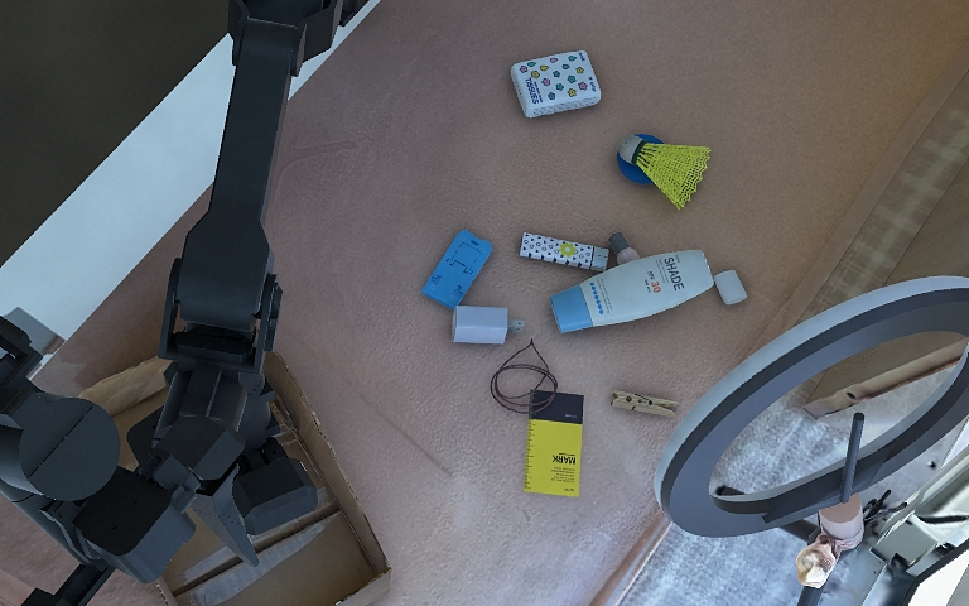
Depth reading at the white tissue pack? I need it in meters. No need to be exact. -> 1.5
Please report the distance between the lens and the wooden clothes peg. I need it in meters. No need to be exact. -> 1.4
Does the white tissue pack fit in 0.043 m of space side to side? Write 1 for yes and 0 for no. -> 0
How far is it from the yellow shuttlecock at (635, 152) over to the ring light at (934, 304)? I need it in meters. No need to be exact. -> 0.6
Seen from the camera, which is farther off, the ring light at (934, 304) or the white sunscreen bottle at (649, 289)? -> white sunscreen bottle
